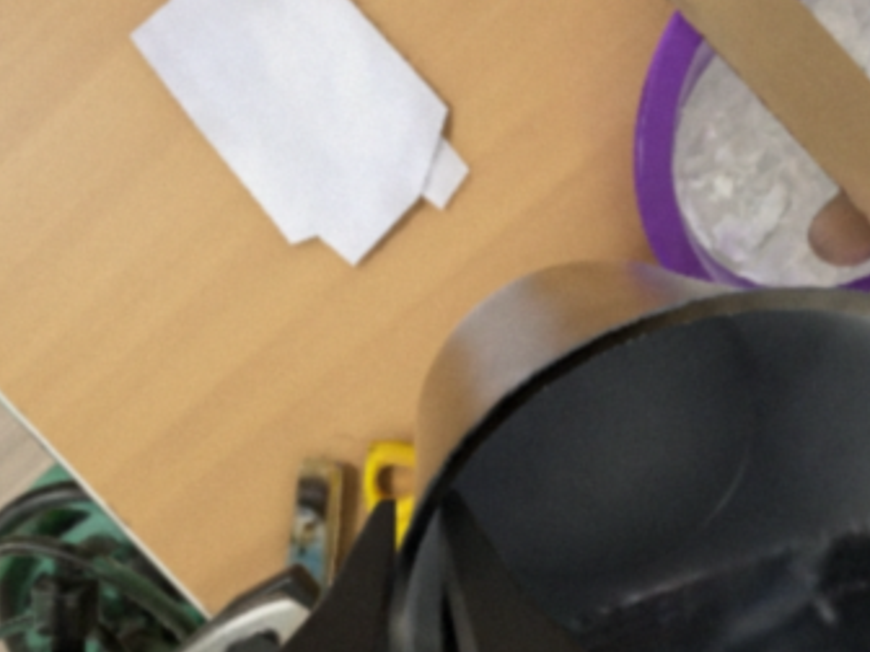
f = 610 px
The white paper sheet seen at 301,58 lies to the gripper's left.
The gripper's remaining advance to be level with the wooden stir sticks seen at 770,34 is 12.7 cm.
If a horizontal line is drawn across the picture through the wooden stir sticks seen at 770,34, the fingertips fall below it.
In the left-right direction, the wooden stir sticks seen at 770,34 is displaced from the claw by 10.6 cm right.
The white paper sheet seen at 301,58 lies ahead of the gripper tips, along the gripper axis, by 19.5 cm.
